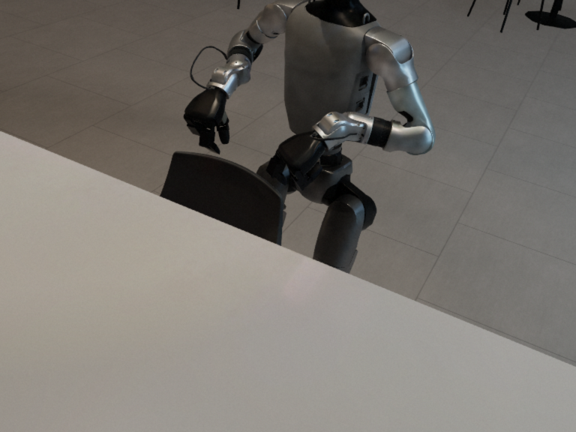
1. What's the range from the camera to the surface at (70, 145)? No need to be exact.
approx. 10 feet
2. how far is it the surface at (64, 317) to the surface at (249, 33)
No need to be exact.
approx. 3 feet
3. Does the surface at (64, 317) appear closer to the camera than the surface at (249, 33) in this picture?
yes
